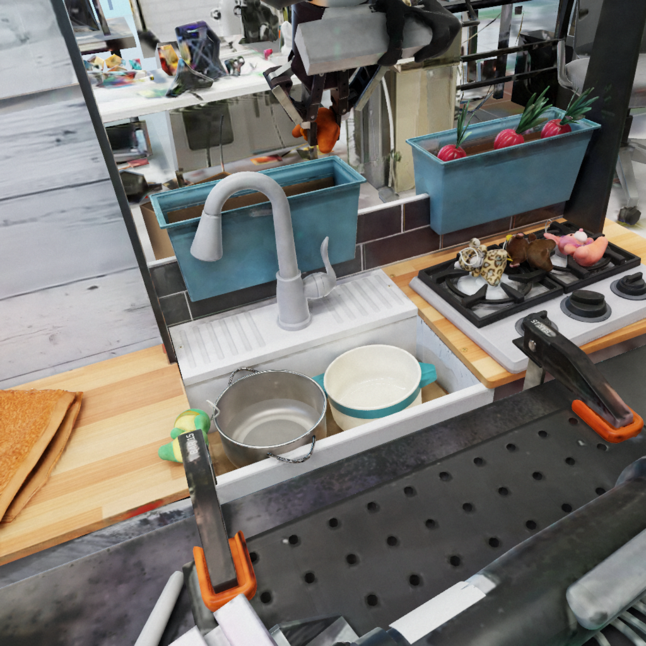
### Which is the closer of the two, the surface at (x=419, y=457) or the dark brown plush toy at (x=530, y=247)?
The surface at (x=419, y=457).

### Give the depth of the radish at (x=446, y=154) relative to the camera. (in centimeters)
75.9 centimeters.

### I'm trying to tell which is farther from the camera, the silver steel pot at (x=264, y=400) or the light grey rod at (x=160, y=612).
The silver steel pot.

